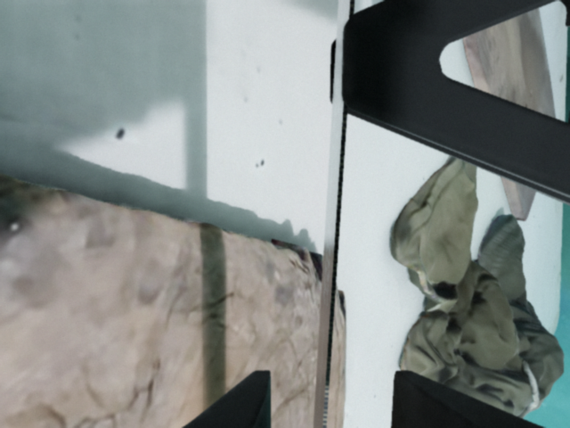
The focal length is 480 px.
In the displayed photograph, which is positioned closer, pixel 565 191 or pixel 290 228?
pixel 565 191

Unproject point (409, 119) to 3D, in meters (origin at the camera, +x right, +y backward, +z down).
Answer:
(0.020, -0.078, -0.015)

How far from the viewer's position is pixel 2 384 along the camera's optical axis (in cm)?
13.3

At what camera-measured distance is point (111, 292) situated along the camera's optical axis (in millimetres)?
155

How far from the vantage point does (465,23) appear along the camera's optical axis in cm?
7.3

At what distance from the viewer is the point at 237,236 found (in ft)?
0.659

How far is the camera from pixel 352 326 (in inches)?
12.94

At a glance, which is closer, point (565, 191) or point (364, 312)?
point (565, 191)

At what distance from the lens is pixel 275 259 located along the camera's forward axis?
218mm

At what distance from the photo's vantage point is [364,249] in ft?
1.067

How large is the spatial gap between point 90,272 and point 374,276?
0.231 meters

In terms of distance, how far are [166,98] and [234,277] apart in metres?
0.077

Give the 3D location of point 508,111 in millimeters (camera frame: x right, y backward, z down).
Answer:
(35, -75, -16)

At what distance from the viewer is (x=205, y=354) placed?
0.190 m

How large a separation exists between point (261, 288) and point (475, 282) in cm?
27.3

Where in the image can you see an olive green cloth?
[435, 230]

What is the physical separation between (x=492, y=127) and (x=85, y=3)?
0.477 ft
